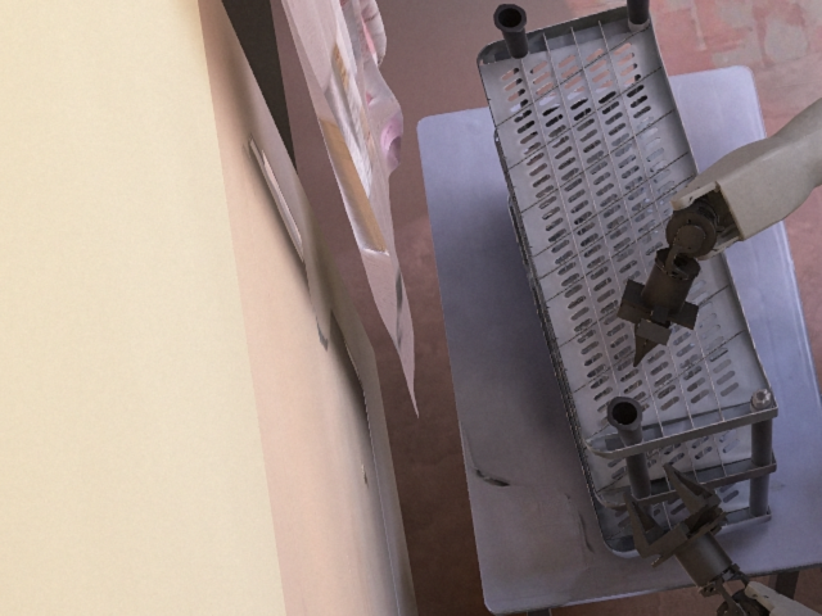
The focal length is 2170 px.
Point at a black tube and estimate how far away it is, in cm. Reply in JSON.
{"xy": [628, 417], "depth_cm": 288.4}
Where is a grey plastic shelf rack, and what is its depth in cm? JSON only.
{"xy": [552, 45], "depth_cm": 317.9}
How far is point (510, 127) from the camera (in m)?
3.112
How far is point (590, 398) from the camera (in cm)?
294.2
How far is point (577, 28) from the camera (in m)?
3.175
